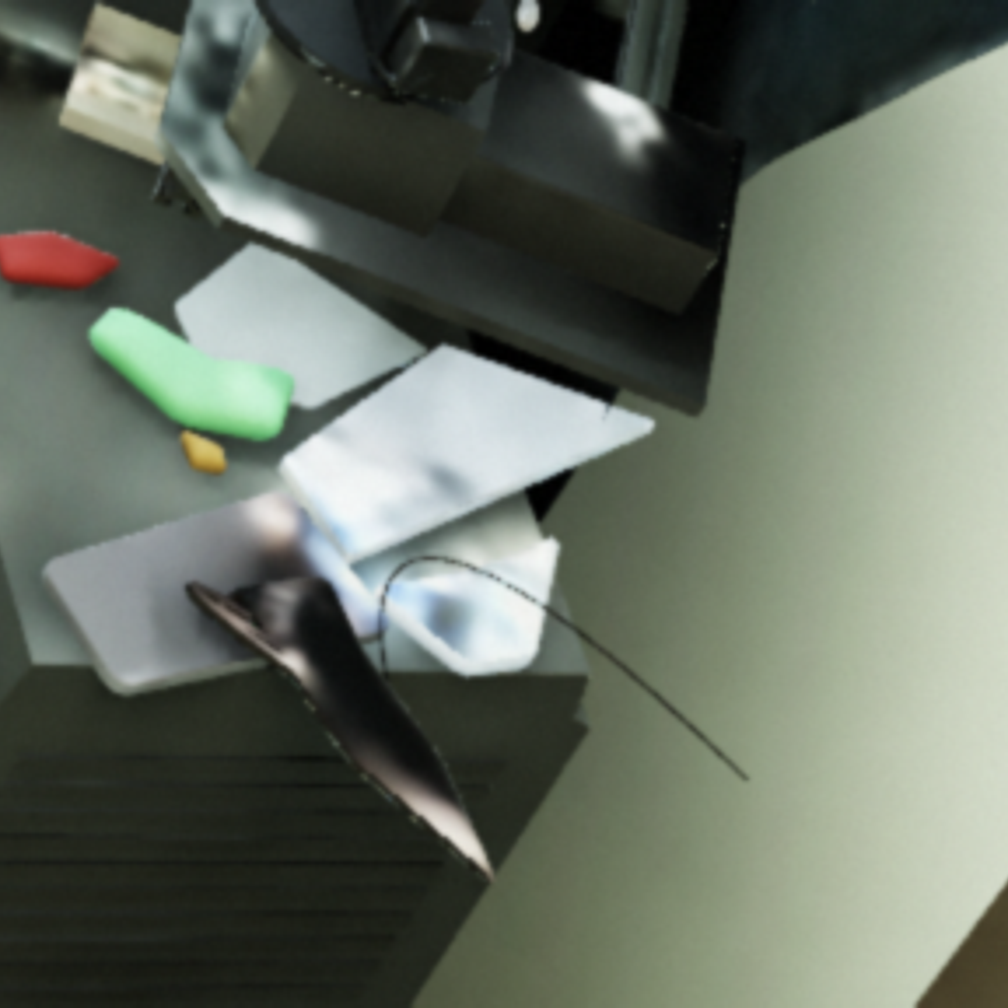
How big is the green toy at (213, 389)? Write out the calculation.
Real size ~ 8.5 cm
Endpoints: (91, 343), (283, 416)
Apparent size = sqrt((283 - 91)**2 + (416 - 343)**2) = 205 px
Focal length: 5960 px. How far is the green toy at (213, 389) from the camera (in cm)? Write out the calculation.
Depth = focal length * real size / apparent size = 5960 * 8.5 / 205 = 247.1 cm
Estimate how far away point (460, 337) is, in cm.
254.9
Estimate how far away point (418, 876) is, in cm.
253.0
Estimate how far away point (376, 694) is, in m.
2.356
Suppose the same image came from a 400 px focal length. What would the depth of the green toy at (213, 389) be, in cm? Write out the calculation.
Depth = focal length * real size / apparent size = 400 * 8.5 / 205 = 16.6 cm
